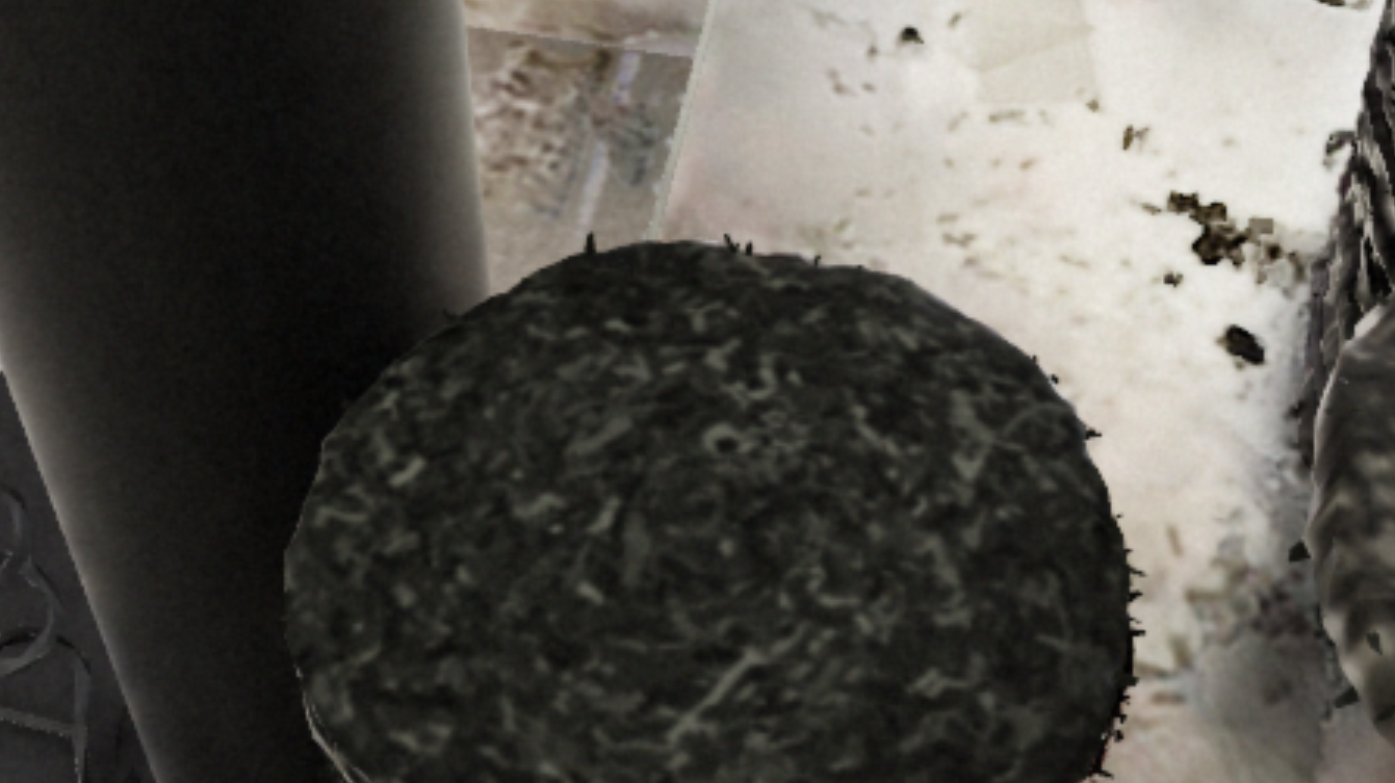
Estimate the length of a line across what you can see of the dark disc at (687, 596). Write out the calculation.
True size ≈ 20.7 cm
Edges: (303, 506), (1116, 697)
Size in the image = sqrt((1116 - 303)^2 + (697 - 506)^2) = 835 px
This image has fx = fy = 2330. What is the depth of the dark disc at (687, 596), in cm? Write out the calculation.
Distance = focal length * true size / size in the image = 2330 * 20.7 / 835 = 57.8 cm
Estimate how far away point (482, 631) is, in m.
0.569
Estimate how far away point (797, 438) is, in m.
0.604
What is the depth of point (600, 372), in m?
0.618
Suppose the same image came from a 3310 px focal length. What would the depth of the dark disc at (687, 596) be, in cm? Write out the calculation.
Distance = focal length * true size / size in the image = 3310 * 20.7 / 835 = 82.1 cm
